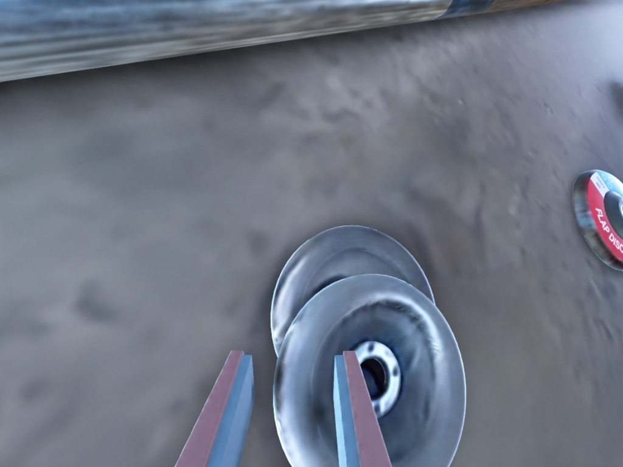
**Question:** Tell me how far into the scene the spot at (591, 67) sits, measured from the camera. Give it in cm. Round it.
**Answer:** Looks like 33 cm.

**Question:** Give me the depth of the spot at (535, 352). Give it in cm. Round it.
**Answer:** Close to 18 cm.

**Question:** depth check: the spot at (544, 333) vs the spot at (25, 344), which is farther
**Answer:** The spot at (544, 333) is the more distant one.

**Question:** distance camera the spot at (395, 103)
Give it in cm. Round it.
**Answer:** Roughly 19 cm.

**Question:** what depth is the spot at (76, 279) at
Give it in cm. Round it.
**Answer:** The camera is 10 cm from the spot at (76, 279).

**Question:** Give me the direct distance from the spot at (214, 199) to the spot at (25, 344). Give it in cm. Round it.
**Answer:** My estimate is 8 cm.

**Question:** Calculate the distance from the spot at (395, 103) to the spot at (535, 352). Give it in cm. Round it.
**Answer:** ~18 cm

**Question:** How far into the scene is the spot at (214, 199), counting from the camera? Give it in cm. Round it.
**Answer:** About 13 cm from the camera.

